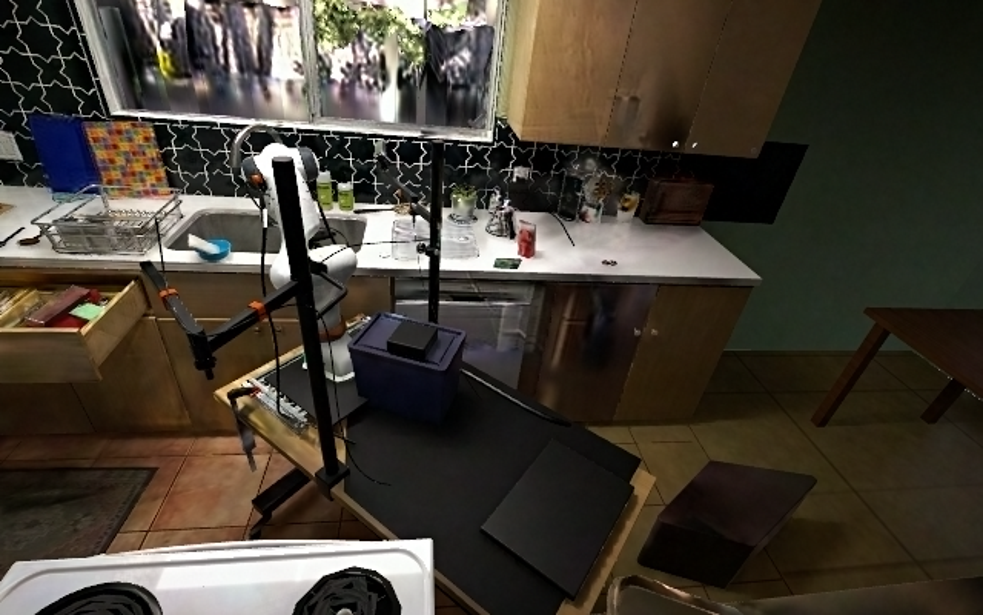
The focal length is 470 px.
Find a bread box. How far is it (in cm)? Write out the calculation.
Pixel: (676, 197)
Edges: (643, 200), (707, 203)
Size in the image = sqrt((707 - 643)**2 + (203 - 200)**2) = 64 px
Physical size ~ 33.5 cm
Depth = focal length * physical size / size in the image = 470 * 33.5 / 64 = 246.0 cm
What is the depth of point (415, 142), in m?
2.170
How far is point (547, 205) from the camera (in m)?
2.427
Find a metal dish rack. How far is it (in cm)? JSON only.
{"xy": [54, 243], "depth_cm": 160.8}
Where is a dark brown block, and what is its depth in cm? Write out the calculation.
Pixel: (687, 538)
Edges: (687, 484), (760, 551)
Size in the image = sqrt((760 - 687)**2 + (551 - 484)**2) = 99 px
Physical size ~ 37.5 cm
Depth = focal length * physical size / size in the image = 470 * 37.5 / 99 = 178.0 cm
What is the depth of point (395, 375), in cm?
133.9
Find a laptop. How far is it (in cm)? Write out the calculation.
Pixel: (581, 505)
Edges: (519, 481), (604, 545)
Size in the image = sqrt((604 - 519)**2 + (545 - 481)**2) = 106 px
Physical size ~ 25.7 cm
Depth = focal length * physical size / size in the image = 470 * 25.7 / 106 = 114.0 cm
